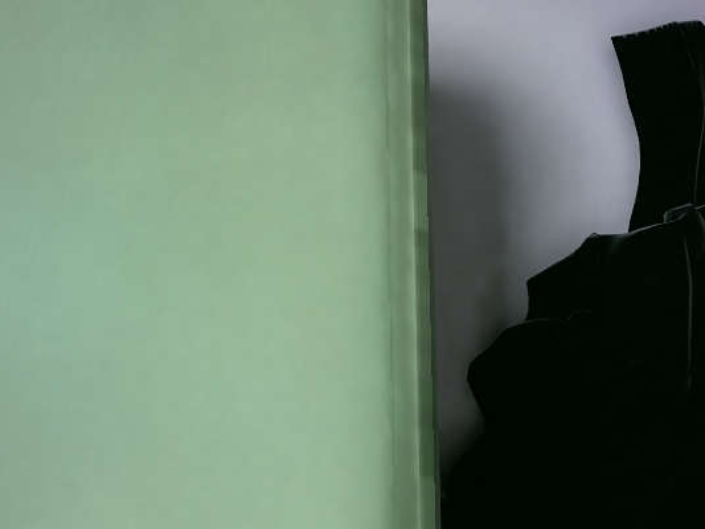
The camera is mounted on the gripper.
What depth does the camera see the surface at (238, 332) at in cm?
About 19.2 centimeters.
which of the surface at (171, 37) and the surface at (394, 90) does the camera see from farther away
My answer is the surface at (171, 37).
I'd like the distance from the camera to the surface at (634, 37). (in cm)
33.2 centimeters.
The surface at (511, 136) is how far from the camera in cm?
Somewhere near 33.1 centimeters.
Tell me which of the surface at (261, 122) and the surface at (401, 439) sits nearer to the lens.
The surface at (401, 439) is nearer.
